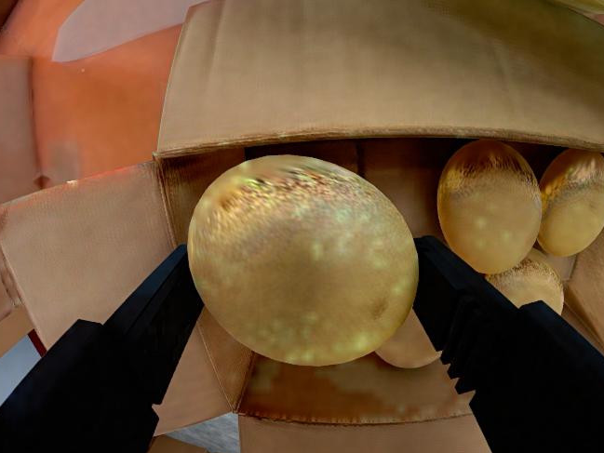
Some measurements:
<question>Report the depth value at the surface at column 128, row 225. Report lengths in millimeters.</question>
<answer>65mm</answer>
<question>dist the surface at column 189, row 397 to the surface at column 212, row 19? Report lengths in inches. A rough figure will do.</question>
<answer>5in</answer>
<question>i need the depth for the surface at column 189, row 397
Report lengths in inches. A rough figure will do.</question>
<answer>3in</answer>
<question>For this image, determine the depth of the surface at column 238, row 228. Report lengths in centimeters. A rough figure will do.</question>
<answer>5cm</answer>
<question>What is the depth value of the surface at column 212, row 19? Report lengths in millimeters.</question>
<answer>64mm</answer>
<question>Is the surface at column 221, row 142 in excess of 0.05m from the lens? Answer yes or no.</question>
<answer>Yes</answer>
